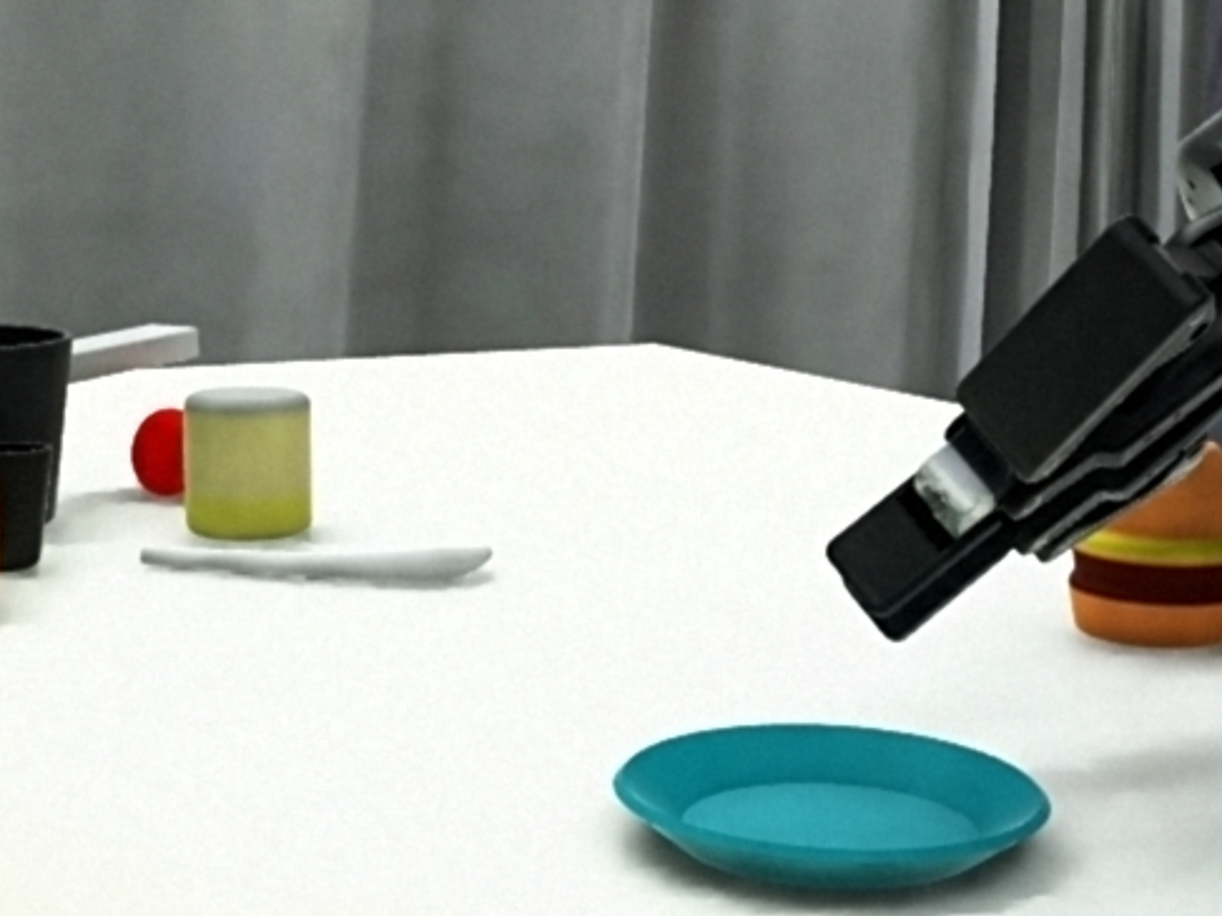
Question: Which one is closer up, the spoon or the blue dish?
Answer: the blue dish

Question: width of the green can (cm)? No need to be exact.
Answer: ~5cm

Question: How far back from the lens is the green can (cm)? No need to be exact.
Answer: ~86cm

